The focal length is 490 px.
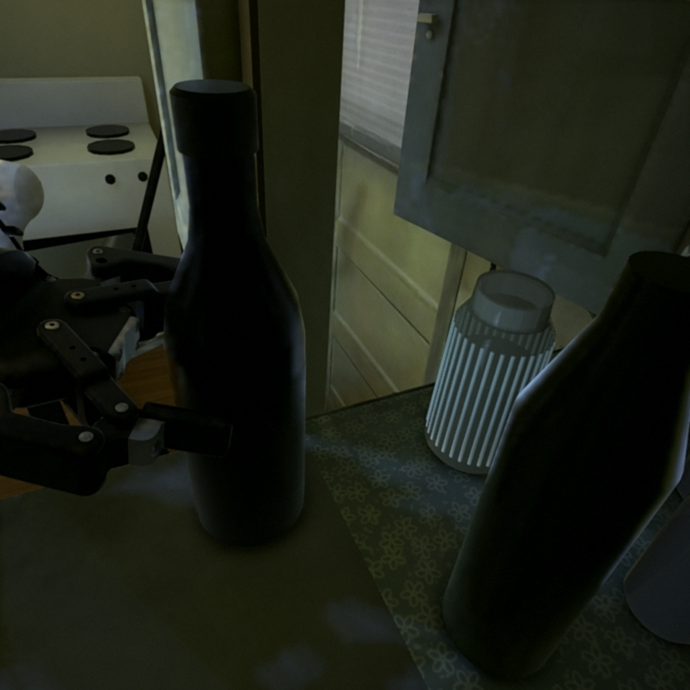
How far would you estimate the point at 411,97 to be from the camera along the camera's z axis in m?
0.679

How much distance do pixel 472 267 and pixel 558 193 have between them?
30.5 cm

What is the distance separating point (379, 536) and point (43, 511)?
21.0cm

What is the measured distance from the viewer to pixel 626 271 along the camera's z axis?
141 mm

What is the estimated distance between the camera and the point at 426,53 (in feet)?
2.088

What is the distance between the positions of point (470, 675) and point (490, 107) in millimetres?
589

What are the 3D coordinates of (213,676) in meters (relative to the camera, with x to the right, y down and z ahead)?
(-0.064, 0.162, 0.239)

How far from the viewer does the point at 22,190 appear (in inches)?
33.52

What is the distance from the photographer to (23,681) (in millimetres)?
233

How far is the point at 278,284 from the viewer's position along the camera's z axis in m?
0.211

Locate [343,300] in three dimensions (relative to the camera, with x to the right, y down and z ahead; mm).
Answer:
(-4, -154, 1705)

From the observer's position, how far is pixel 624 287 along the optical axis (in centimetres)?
14.1

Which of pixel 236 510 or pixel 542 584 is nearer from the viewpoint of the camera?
pixel 542 584

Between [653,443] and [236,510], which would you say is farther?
[236,510]

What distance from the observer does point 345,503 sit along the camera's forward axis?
0.322 meters

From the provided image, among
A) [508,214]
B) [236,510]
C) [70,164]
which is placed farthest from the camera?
[70,164]

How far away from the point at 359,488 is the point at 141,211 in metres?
1.262

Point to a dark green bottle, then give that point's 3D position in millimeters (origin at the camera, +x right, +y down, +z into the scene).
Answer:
(257, 499), at (-47, 83, 263)
